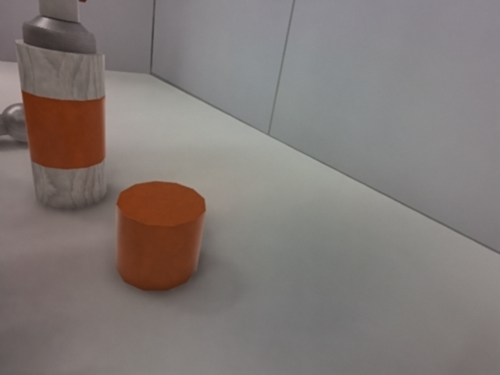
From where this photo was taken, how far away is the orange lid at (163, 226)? 13.4 cm.
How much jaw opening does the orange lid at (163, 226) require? 4.1 cm.
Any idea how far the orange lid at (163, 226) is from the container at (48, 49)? 11.2 cm.
